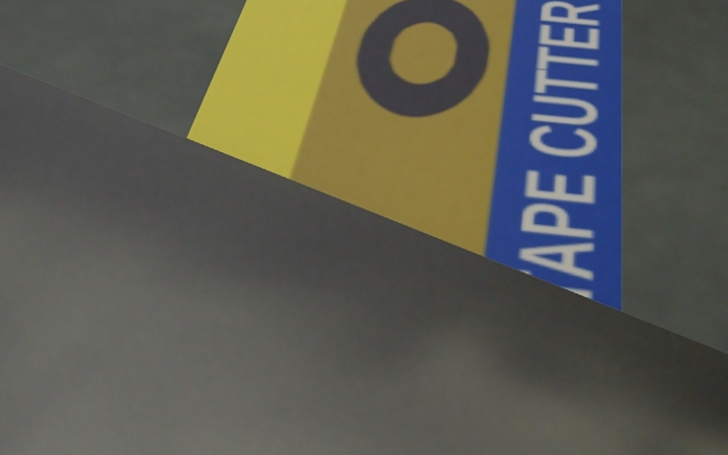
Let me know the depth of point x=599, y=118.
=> about 260 millimetres
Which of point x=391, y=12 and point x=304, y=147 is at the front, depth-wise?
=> point x=304, y=147
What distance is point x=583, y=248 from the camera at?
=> about 229 millimetres
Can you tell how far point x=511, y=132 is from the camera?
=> about 256 millimetres
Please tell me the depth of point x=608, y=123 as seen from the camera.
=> about 258 millimetres
